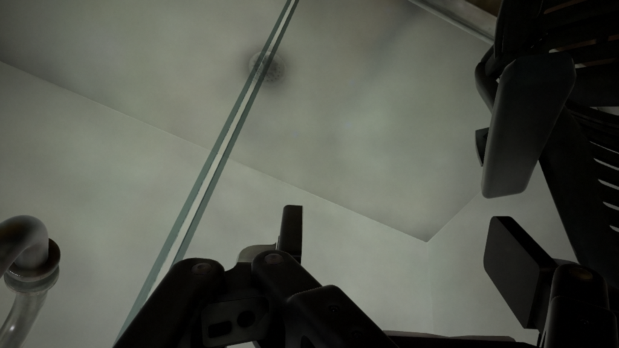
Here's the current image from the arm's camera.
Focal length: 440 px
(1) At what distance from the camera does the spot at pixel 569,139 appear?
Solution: 44.7 centimeters
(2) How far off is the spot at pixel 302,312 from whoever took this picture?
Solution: 9.3 centimeters
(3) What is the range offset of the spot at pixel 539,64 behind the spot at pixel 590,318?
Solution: 20.8 centimeters
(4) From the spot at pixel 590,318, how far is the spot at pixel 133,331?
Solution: 9.4 centimeters
